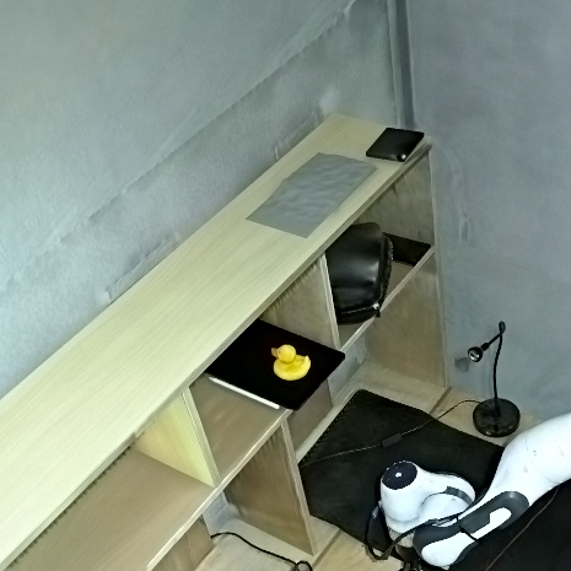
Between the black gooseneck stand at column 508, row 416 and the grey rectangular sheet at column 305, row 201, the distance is 0.85 m.
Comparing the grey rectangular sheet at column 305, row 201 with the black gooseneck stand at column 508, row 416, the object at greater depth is the black gooseneck stand.
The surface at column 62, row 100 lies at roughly 1.64 m from the camera.
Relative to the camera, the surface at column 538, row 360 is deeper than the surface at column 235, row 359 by 0.76 m.
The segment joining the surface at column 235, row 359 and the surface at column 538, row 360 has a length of 1.13 m.
